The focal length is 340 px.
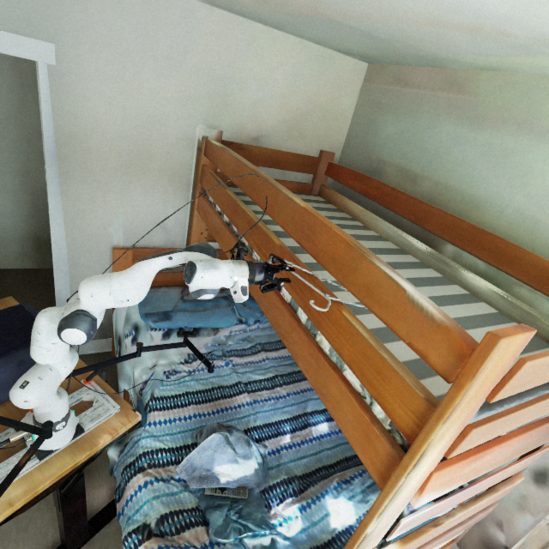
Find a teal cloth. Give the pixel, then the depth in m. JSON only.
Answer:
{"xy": [226, 515], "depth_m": 1.370}

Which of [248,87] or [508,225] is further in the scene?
[248,87]

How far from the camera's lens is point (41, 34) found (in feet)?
5.638

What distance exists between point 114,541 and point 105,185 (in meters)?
2.023

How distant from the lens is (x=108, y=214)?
7.529 ft

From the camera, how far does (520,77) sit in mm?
1640

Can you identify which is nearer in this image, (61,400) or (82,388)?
(61,400)

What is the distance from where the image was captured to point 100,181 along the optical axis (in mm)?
2174

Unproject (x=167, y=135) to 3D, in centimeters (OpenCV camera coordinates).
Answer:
(-69.6, -90.8, 220.0)

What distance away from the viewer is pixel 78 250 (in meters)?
2.333

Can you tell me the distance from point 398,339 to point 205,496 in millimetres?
1041

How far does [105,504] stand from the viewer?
1866mm

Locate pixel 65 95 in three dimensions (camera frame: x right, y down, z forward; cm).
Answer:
(-116.3, -99.6, 188.1)

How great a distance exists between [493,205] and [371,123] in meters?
1.152

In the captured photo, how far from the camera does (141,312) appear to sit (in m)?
2.284

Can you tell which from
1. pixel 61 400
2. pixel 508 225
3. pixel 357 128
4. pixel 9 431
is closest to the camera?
pixel 61 400

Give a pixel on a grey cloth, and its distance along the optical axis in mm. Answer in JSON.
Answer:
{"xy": [218, 449], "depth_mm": 1454}

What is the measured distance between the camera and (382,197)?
2.205 metres

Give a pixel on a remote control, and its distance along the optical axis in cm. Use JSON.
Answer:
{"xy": [219, 491], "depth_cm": 142.8}

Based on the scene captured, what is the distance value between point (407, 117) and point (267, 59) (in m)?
1.002
